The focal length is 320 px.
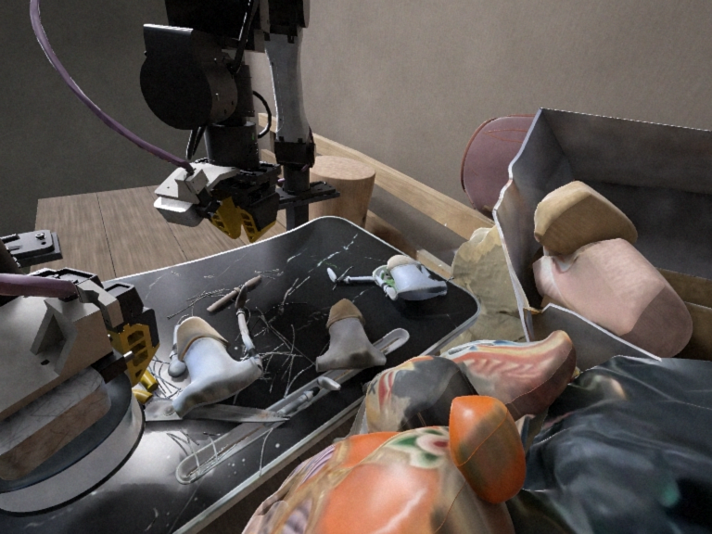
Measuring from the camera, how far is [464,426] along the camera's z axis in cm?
14.3

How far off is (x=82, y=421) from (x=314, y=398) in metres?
0.23

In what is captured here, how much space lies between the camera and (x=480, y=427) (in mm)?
140

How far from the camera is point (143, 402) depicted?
308 millimetres

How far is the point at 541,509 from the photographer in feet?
0.52

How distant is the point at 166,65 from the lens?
24.5 centimetres

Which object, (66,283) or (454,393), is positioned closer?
(66,283)

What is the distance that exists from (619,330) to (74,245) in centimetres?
151.5

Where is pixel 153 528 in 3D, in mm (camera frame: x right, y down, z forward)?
(-150, 194, 236)

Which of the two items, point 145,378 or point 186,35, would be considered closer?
point 186,35

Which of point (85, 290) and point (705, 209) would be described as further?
point (705, 209)

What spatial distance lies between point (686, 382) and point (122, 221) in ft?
5.40

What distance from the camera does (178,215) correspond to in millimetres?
316

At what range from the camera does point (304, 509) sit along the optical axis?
161 mm

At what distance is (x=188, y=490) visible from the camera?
0.845ft

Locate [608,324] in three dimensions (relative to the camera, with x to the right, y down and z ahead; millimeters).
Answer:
(217, 49, 274)

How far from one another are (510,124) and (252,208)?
70.6 cm
